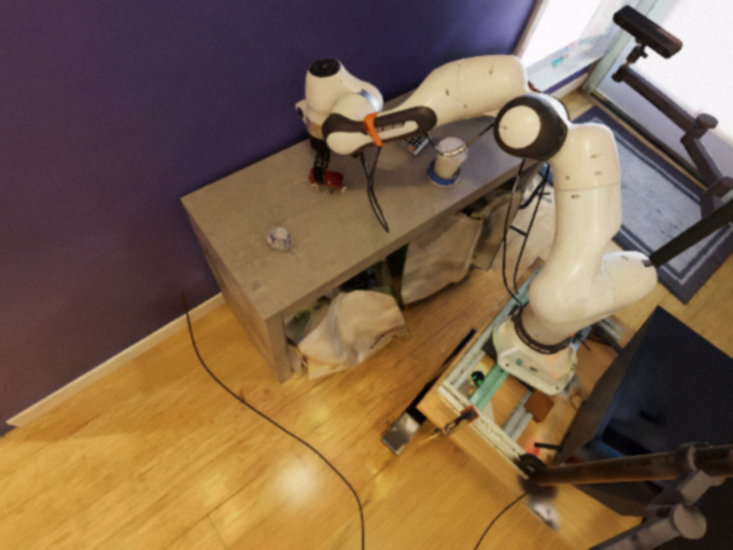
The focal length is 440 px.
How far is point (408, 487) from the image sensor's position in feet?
5.473

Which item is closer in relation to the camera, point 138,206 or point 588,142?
point 588,142

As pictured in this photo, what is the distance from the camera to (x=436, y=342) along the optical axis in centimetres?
194.0

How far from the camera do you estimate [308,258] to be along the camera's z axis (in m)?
1.198

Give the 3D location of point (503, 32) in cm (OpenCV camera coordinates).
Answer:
(53.5, -94.6, 171.4)

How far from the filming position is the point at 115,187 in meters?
1.070

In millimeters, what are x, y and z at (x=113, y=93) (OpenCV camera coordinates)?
(-513, -368, 891)

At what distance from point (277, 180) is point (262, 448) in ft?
3.337

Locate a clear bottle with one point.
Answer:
[275, 243]

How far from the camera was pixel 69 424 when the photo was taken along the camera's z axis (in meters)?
1.626

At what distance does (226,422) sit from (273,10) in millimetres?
1399

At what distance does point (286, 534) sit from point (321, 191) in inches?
47.31

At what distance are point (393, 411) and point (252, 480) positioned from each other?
590mm

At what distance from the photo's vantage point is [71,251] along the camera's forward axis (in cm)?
113.6

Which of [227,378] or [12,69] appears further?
[227,378]

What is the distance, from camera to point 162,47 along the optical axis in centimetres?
88.3

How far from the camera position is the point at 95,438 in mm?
1616
